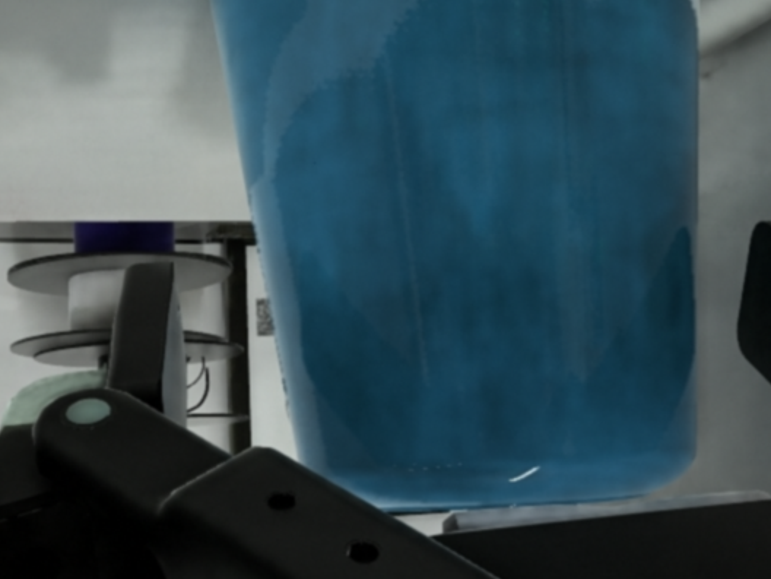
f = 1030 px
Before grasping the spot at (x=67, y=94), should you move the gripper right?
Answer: No.
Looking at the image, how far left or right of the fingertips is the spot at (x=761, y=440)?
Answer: 7.1 cm to the right.
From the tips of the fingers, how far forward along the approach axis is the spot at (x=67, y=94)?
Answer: 6.3 cm.
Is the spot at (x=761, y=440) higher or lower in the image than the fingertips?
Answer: Lower.
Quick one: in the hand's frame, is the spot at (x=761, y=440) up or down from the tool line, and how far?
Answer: 4.9 cm down.
